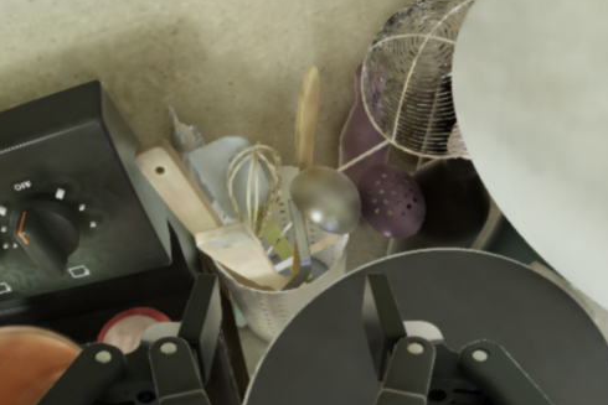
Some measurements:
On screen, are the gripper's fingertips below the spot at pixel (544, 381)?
No.
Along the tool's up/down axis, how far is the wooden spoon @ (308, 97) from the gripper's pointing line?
Up: 40 mm.
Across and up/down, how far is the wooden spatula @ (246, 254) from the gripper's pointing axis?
Left: 26 mm and down: 35 mm.
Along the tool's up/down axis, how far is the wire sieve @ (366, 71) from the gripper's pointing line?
Up: 56 mm.
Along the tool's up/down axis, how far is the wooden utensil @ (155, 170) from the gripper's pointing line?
Up: 2 mm.
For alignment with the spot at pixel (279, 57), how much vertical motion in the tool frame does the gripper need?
Up: 63 mm.
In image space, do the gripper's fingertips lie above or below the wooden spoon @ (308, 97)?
Below.
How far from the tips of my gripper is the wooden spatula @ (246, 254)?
94 mm.
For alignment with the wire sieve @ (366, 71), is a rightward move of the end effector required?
Yes.
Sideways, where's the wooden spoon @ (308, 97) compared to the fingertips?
Right: 14 mm.
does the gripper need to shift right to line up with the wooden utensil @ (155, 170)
No.
